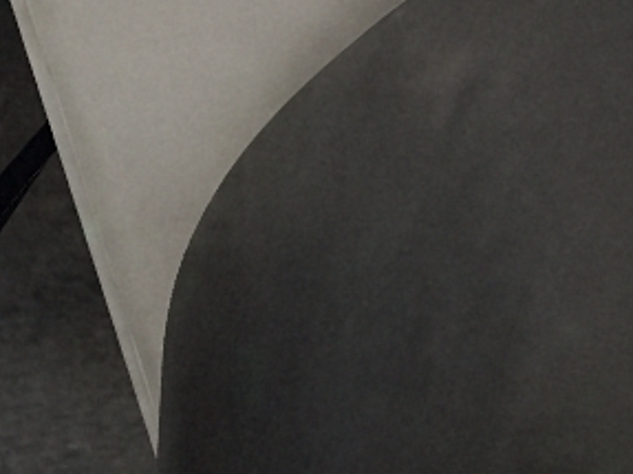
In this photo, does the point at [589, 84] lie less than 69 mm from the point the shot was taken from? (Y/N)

N

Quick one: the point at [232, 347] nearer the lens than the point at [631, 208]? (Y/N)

N

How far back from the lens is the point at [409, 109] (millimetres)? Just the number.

108

